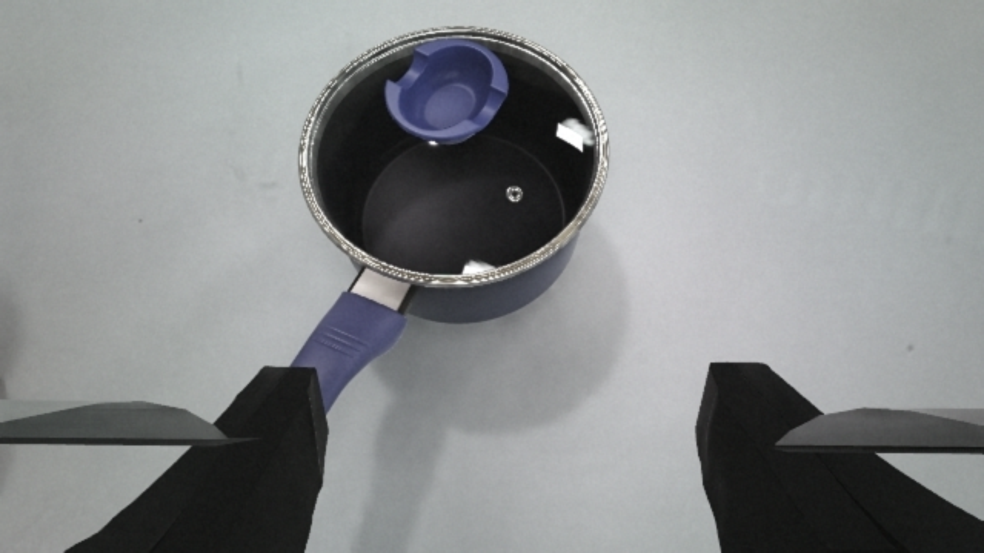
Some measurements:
Say how the jaws should travel, in their own frame, to arrive at the point at <477, 49>. Answer: 0.011 metres to the left, 0.039 metres up, 0.203 metres forward
Advance the TCP 0.1 metres along its approach direction: would it remain short of the glass lid seen at <443, 149>? Reply YES or NO. Answer: YES
Check whether the point at <365, 346> sits less than 0.07 metres away from the jaw tips. Reply YES or NO. Answer: NO
Please find the distance between the point at <328, 364> and the gripper's fingertips. Answer: 0.151 metres
what sideways move puts the gripper in line with the glass lid seen at <443, 149>? Answer: 0.028 metres to the left
